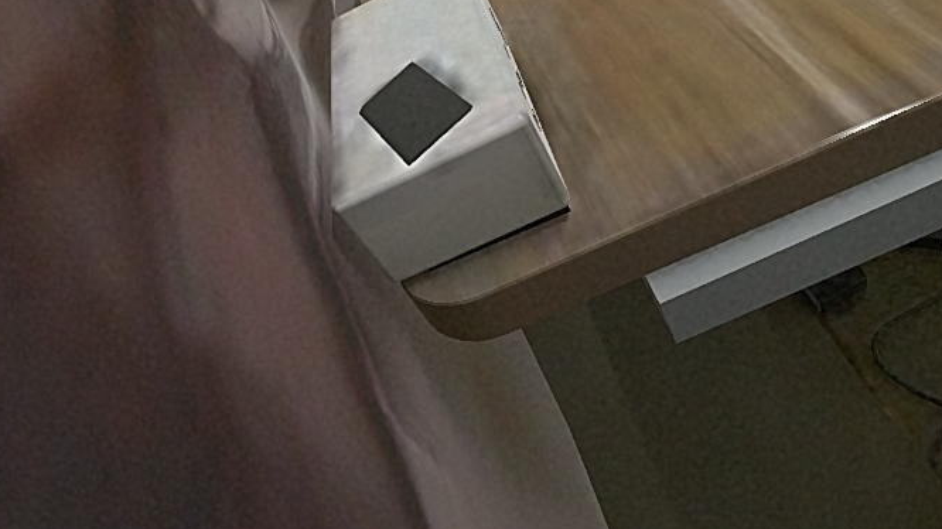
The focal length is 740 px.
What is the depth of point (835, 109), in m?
0.25
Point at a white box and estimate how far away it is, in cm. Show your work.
Location: (436, 65)
Edge pixels: (331, 162), (521, 80)
Size in the image = sqrt((521 - 331)**2 + (162 - 80)**2) = 207 px
Real size ~ 7.3 cm
Distance from the camera = focal length * real size / size in the image = 740 * 7.3 / 207 = 26.1 cm
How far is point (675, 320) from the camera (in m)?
0.26
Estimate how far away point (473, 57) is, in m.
0.27
